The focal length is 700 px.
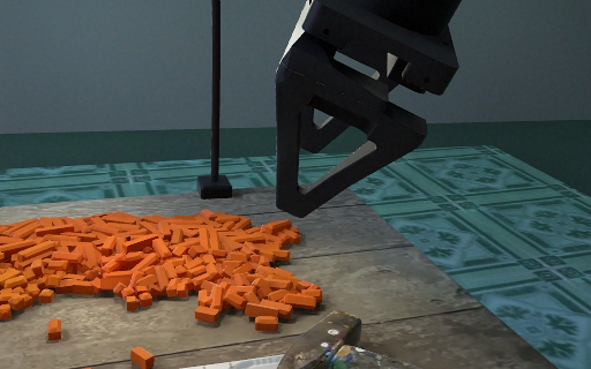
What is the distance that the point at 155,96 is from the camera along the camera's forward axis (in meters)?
2.001

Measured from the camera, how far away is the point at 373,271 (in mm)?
532

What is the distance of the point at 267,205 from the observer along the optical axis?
64.7 cm

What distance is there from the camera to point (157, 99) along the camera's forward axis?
6.583 feet

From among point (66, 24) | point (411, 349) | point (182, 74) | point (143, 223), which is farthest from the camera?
point (182, 74)

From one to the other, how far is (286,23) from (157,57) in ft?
1.264

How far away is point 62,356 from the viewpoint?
409mm

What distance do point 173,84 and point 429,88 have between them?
178.6 cm

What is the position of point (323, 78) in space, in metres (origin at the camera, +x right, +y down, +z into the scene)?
(0.011, -0.042, 0.279)

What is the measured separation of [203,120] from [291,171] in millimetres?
1776

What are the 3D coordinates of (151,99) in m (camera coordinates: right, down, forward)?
(-0.413, -0.244, 2.002)

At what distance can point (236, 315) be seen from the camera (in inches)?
18.18

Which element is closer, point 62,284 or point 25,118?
point 62,284

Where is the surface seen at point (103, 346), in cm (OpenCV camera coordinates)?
(-11.6, 9.8, 42.1)

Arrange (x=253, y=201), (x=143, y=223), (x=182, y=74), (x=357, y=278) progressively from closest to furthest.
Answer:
(x=357, y=278) < (x=143, y=223) < (x=253, y=201) < (x=182, y=74)

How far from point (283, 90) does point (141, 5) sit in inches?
68.25

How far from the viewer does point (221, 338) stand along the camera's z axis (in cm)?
43.5

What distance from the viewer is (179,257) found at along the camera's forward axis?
1.676 feet

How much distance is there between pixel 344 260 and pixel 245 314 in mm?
120

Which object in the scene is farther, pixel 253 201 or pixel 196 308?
pixel 253 201

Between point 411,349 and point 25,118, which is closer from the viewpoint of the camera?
point 411,349

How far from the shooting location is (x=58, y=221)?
55.6 cm

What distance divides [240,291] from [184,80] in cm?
160.8
